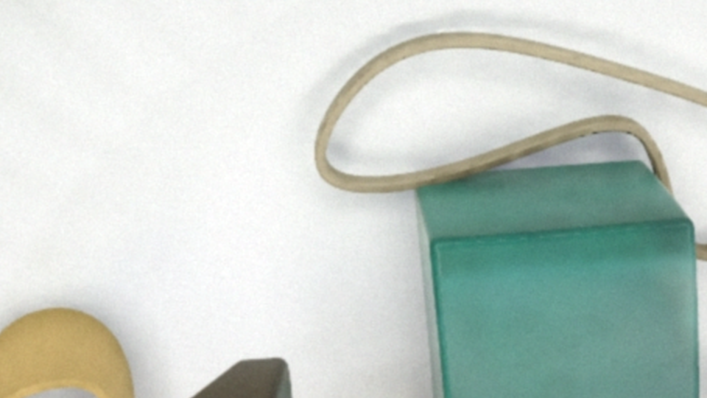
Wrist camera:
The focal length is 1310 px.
Query: Tell me the distance from the viewpoint to point 706,140. Use a full sentence.
Result: Point 706,140 lies at roughly 6.8 inches from the camera.
Query: Is point 295,221 in excess of 10 inches from the lens? True or false?
Result: false
Query: Say the depth of the small green block near 570,330. Use a full sentence.
Result: The distance between the lens and the small green block near 570,330 is 6.1 inches.
Query: Let me check the distance from point 295,221 to point 460,78. Use a full sentence.
Result: The vector from point 295,221 to point 460,78 has a length of 1.2 inches.
Query: In this picture, how far from the camera is point 460,78? Use a full sentence.
Result: The camera depth at point 460,78 is 6.7 inches.
Query: Estimate how far from the lens point 388,279 is. Use a full sentence.
Result: From the viewpoint of this photo, point 388,279 is 7.1 inches away.
Query: camera to point 281,179 distance pls
Use a full sentence.
Result: The z-distance from the camera to point 281,179 is 6.9 inches.
